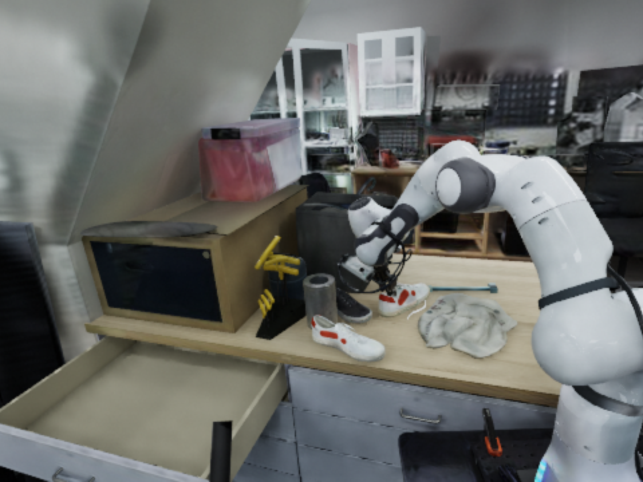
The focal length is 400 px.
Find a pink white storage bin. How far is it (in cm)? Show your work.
Pixel: (251, 164)
Edges: (247, 138), (254, 201)
Apparent size = √((254 - 247)² + (201 - 138)²) = 63 px
Real size ≈ 23.5 cm
Depth = focal length · real size / apparent size = 400 · 23.5 / 63 = 149.2 cm
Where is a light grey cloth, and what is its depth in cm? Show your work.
Pixel: (450, 317)
Edges: (422, 315), (506, 334)
Apparent size = √((506 - 422)² + (334 - 315)²) = 86 px
Real size ≈ 25.4 cm
Depth = focal length · real size / apparent size = 400 · 25.4 / 86 = 118.1 cm
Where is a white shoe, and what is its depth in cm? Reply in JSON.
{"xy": [387, 304], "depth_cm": 131.2}
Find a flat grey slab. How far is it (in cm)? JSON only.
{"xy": [114, 229], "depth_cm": 128.1}
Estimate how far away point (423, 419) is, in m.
1.06
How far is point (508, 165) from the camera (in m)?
0.73
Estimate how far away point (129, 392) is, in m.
1.30
